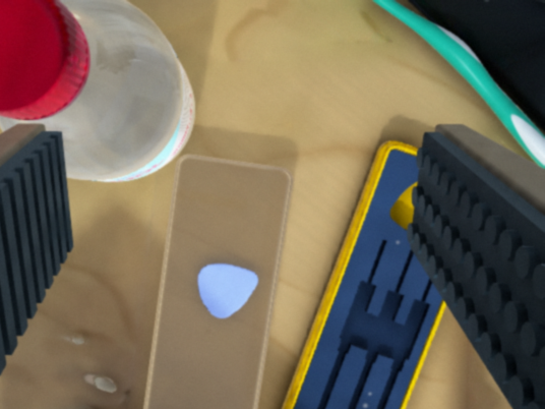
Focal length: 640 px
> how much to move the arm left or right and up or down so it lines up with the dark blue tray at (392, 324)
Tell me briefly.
I'd say 8.6 centimeters right and 14.2 centimeters down.
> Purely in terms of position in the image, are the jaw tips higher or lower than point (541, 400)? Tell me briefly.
The jaw tips are higher in the image.
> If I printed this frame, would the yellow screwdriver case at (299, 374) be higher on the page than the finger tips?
No.
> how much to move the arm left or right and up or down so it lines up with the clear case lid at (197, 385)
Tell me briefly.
I'd say 1.9 centimeters left and 18.0 centimeters down.
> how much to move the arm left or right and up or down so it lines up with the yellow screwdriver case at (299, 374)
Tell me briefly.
I'd say 3.6 centimeters right and 16.9 centimeters down.
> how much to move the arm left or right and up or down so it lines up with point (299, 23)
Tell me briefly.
I'd say 3.3 centimeters right and 0.5 centimeters up.
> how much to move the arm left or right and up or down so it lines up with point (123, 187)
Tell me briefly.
I'd say 5.9 centimeters left and 7.6 centimeters down.
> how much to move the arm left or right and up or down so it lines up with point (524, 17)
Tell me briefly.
I'd say 14.6 centimeters right and 0.9 centimeters up.
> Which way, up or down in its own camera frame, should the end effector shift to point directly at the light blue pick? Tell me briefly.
Go down to aim at the light blue pick.
